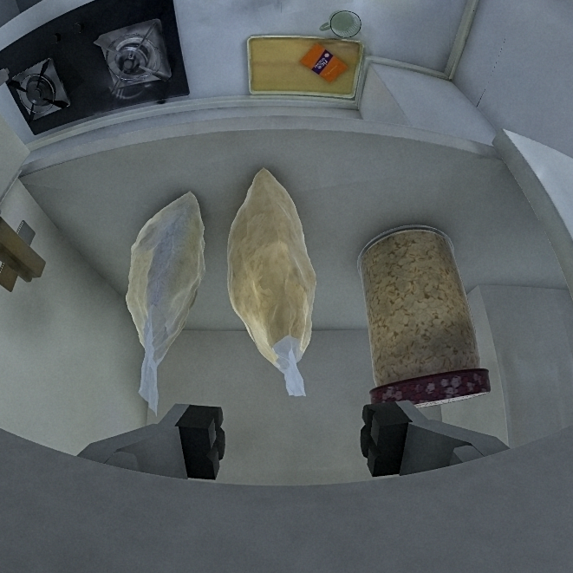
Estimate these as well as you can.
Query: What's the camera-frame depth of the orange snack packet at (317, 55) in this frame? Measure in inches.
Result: 27.3in
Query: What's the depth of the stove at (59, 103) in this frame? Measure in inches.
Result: 27.2in
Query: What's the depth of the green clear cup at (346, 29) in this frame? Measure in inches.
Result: 24.4in
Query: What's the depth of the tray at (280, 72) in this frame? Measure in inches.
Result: 29.9in
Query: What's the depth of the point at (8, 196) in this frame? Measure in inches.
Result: 5.9in
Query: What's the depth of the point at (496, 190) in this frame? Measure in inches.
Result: 7.4in
